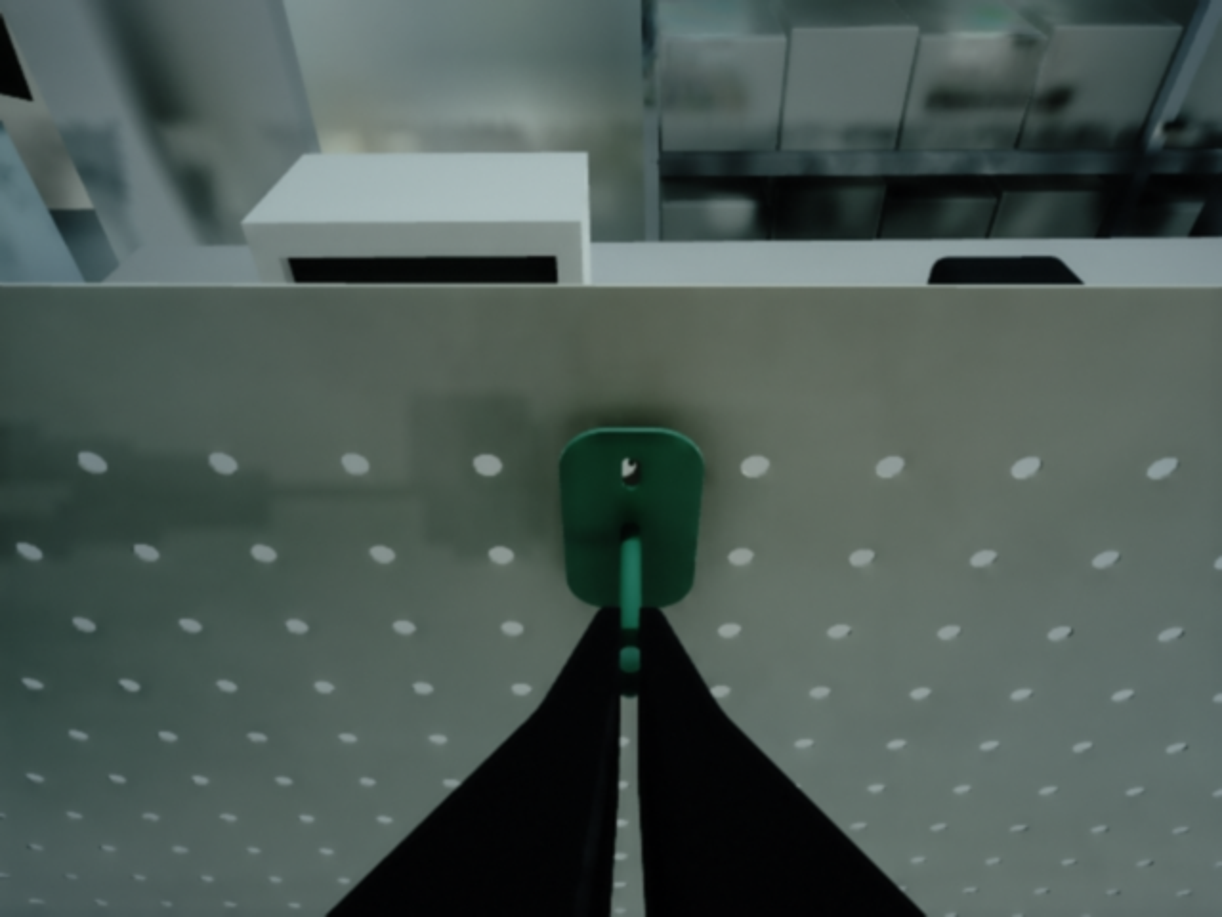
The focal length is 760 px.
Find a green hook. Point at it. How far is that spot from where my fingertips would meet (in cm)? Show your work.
Where the fingertips would meet: pixel (629, 637), depth: about 11.7 cm
Green hook: pixel (629, 556), depth: about 12.7 cm
Forward = object depth - fingertip depth = 12.7 - 11.7 = 1.0 cm
Right of the fingertips: about 0.0 cm
Down from the fingertips: about -1.1 cm
Straight-line distance = sqrt(forward^2 + right^2 + down^2) = sqrt(1.0^2 + 0.0^2 + (-1.1)^2) = 1.5 cm
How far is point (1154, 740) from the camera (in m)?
0.209
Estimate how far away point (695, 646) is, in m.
0.184
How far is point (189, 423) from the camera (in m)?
0.141
